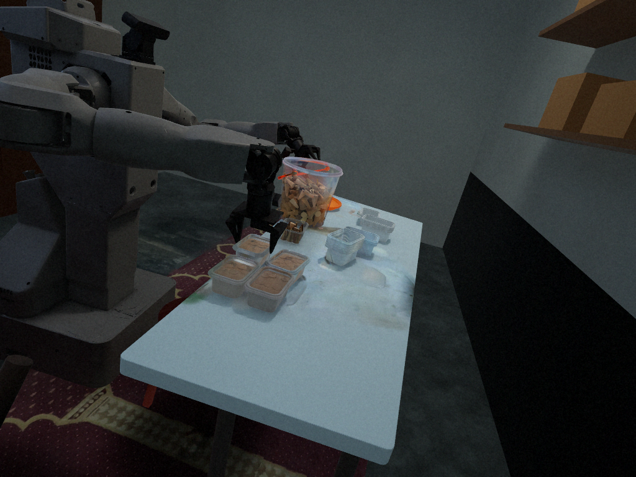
Camera-to-spot at <23, 212> range?
[1] 5.98m [2] 2.85m [3] 12.55m [4] 1.36m
4
Camera-to-filled container located at <264, 287> range?
[1] 1.27m [2] 0.76m
2
Camera-to-spot at <51, 290> range?
[1] 5.13m [2] 1.33m [3] 3.27m [4] 2.09m
2
Camera-to-clear bucket located at <325, 183> range?
[1] 1.21m [2] 2.49m [3] 5.10m
1
Camera-to-spot at <61, 257> range?
[1] 2.68m [2] 1.36m [3] 1.91m
2
